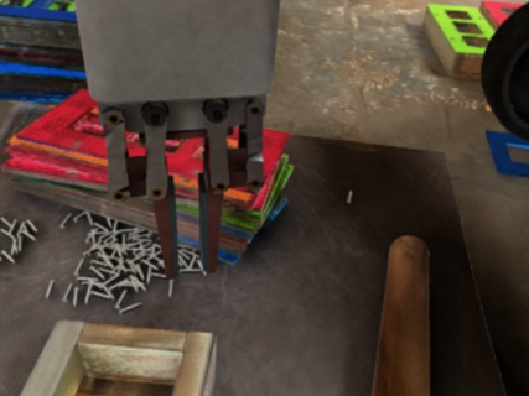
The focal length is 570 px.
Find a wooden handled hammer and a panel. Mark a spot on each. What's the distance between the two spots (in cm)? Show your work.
Wooden handled hammer: at (408, 352), depth ≈ 31.2 cm
Panel: at (74, 41), depth ≈ 56.5 cm
Difference across the image ≈ 35.5 cm
Depth difference = 56.5 - 31.2 = 25.3 cm
Straight-line distance = √(difference across the image² + depth difference²) = √(35.5² + 25.3²) = 43.6 cm
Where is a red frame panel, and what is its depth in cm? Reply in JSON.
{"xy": [61, 136], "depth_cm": 41.2}
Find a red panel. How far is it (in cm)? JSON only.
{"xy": [77, 166], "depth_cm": 39.1}
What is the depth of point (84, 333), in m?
0.292
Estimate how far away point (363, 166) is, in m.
0.506
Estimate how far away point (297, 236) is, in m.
0.422
